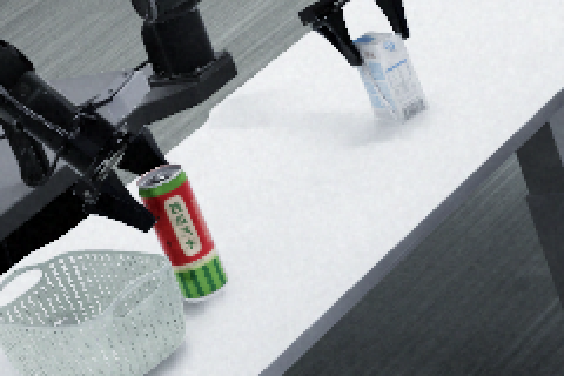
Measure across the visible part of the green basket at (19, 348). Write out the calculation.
Actual size ~ 20.6 cm
Edge pixels: (2, 350), (178, 291)
Size in the image = sqrt((178 - 2)**2 + (350 - 291)**2) = 186 px
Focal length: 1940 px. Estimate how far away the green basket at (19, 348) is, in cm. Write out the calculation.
Distance from the camera = focal length * actual size / size in the image = 1940 * 20.6 / 186 = 214.9 cm
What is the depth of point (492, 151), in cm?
217.8
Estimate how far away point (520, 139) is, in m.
2.210
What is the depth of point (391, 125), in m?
2.383
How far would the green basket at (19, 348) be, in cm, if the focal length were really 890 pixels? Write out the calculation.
Distance from the camera = focal length * actual size / size in the image = 890 * 20.6 / 186 = 98.6 cm
